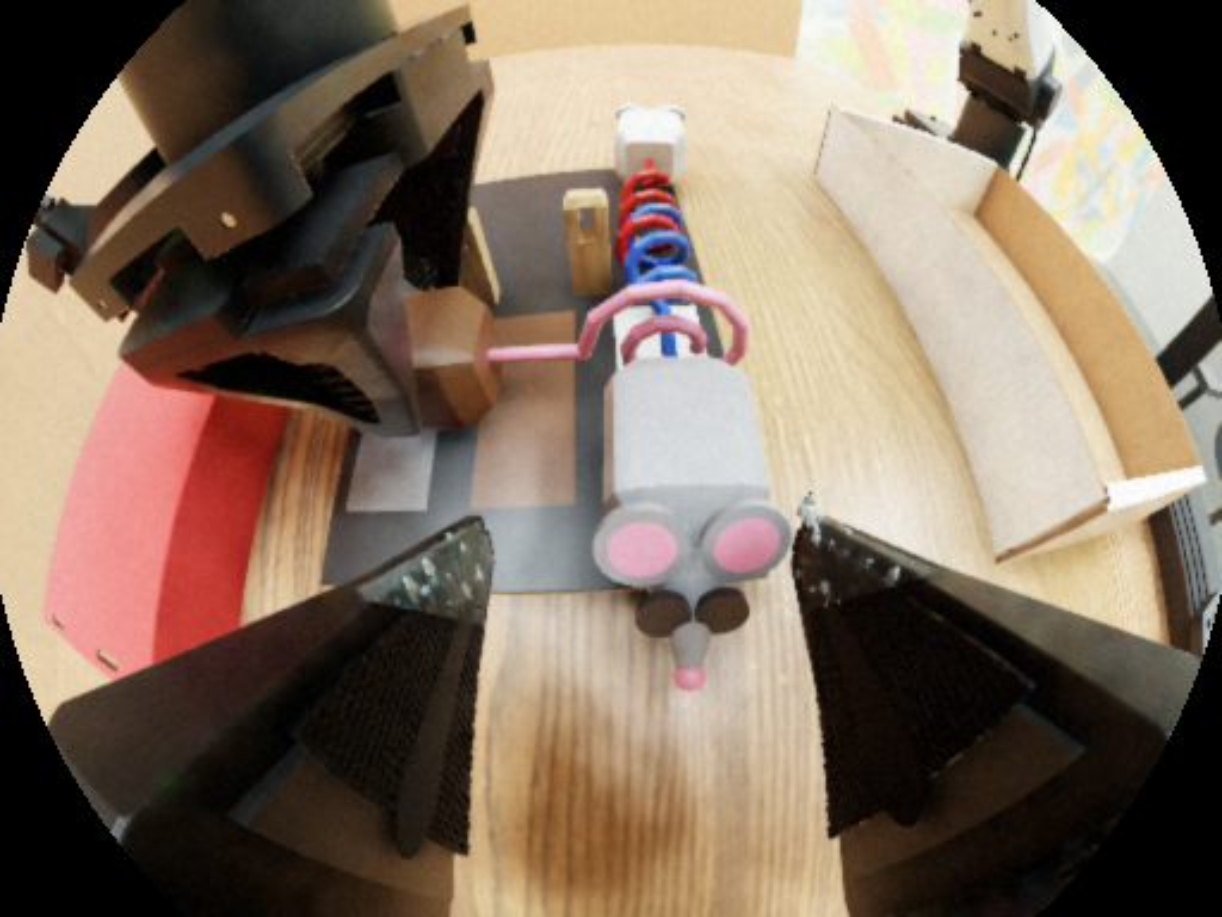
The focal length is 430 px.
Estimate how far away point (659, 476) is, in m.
0.091
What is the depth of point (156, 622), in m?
0.077
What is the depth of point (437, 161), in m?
0.098
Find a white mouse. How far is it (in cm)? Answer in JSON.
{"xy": [662, 163], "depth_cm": 19.8}
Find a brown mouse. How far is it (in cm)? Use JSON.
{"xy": [452, 390], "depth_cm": 12.1}
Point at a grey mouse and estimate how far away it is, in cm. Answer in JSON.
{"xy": [679, 519], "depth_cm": 8.8}
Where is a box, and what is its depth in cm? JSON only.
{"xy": [939, 220], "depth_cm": 13.1}
